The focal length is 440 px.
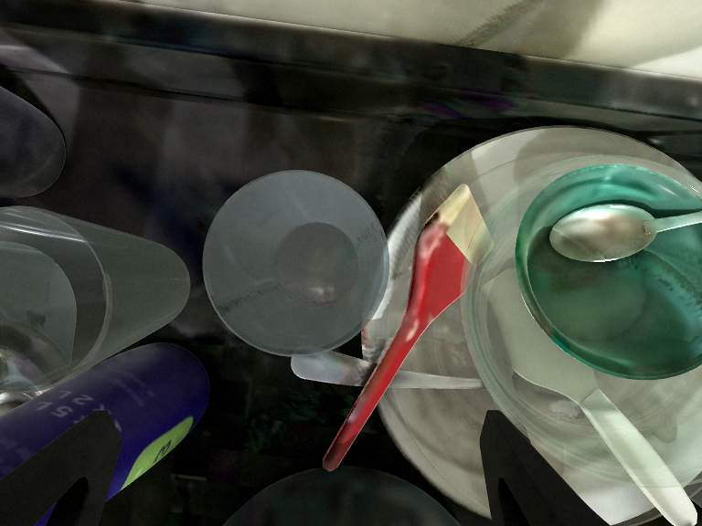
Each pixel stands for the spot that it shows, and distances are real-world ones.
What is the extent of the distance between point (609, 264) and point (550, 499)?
242mm

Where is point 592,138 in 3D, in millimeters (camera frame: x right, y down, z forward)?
(157, -81, 284)

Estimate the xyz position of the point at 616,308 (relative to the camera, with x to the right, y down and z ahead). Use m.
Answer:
(0.166, 0.028, 0.272)

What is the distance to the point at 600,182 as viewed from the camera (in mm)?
253

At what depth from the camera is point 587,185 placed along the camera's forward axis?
25.4 cm

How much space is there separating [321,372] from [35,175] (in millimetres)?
240

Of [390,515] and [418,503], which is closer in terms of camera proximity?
[390,515]

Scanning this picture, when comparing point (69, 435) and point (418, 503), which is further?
point (418, 503)

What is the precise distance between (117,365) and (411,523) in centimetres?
19.4

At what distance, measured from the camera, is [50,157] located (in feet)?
1.006

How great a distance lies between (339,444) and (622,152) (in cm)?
25.7

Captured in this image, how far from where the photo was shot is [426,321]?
257mm

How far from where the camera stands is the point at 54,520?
98 millimetres

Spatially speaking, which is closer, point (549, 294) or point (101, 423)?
point (101, 423)

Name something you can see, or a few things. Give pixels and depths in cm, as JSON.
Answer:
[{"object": "drinking cup", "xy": [302, 244], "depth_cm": 31.9}, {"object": "red plastic utensil", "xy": [441, 279], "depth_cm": 25.6}]

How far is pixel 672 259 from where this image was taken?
0.263 m

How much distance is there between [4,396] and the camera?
46.1 cm

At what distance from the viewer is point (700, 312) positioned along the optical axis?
24.0 centimetres
